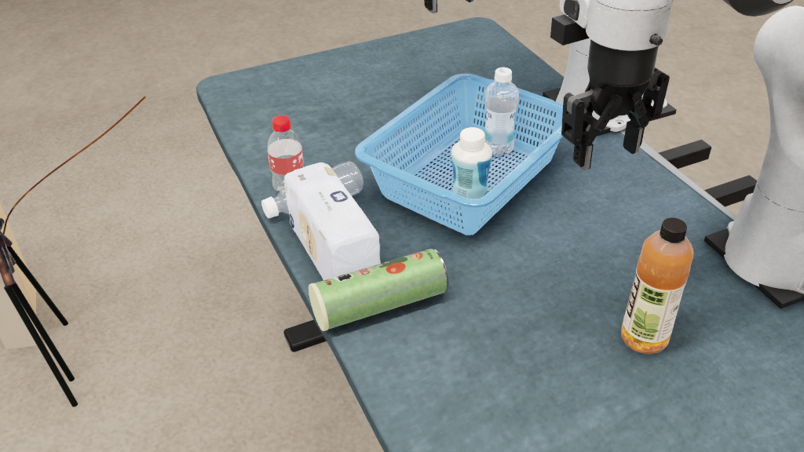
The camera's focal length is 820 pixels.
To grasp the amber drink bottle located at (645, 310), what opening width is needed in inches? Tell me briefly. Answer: Probably around 2.5 in.
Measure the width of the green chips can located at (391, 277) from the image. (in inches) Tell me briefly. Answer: Around 2.7 in, I'd say.
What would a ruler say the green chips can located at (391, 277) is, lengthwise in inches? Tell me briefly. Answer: Approximately 7.4 in.
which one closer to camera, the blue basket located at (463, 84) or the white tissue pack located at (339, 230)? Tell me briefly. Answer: Looks like the white tissue pack.
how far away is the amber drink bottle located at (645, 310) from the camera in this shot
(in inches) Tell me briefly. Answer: Roughly 43.0 in from the viewpoint.
